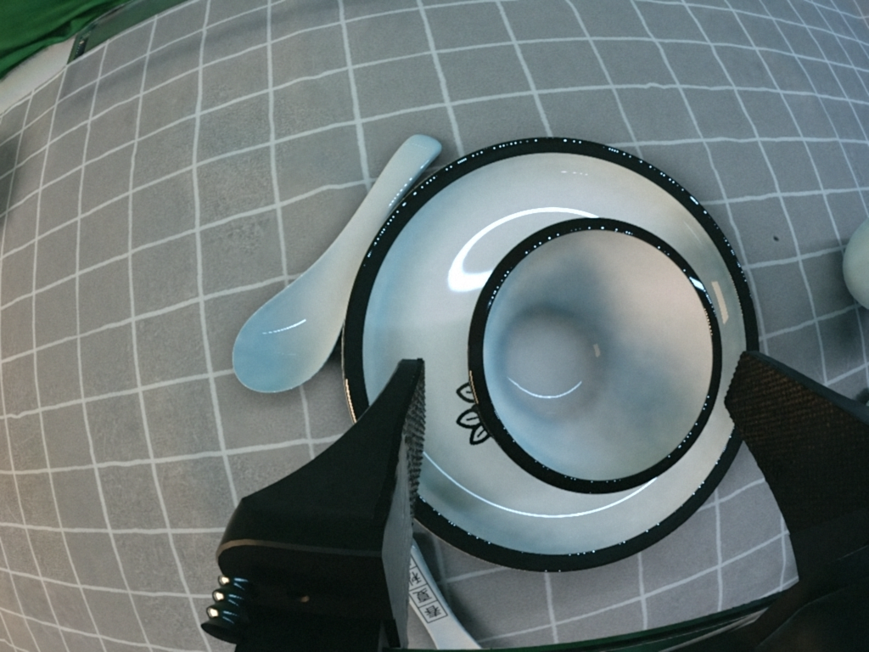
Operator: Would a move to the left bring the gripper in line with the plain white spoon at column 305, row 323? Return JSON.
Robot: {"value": true}
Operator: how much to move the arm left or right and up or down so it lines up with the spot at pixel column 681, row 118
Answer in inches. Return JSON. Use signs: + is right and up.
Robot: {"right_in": 3.7, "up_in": 3.1}
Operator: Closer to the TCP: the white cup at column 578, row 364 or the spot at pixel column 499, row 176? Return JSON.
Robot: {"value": "white cup at column 578, row 364"}
